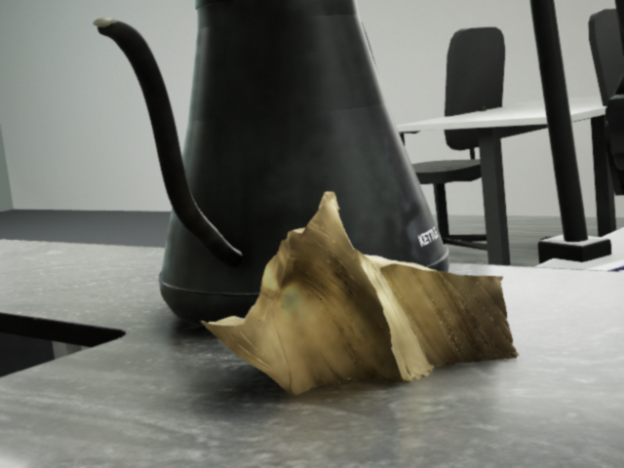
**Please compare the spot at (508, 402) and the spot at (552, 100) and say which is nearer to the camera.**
the spot at (508, 402)

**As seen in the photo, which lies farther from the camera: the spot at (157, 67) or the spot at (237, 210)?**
the spot at (237, 210)

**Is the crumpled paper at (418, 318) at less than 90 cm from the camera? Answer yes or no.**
yes

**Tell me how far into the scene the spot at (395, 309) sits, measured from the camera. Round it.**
38 cm

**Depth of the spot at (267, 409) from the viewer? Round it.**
36 cm

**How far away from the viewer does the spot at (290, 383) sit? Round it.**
37 cm

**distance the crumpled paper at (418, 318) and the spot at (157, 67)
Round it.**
14 cm

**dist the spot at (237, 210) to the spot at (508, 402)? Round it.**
18 cm

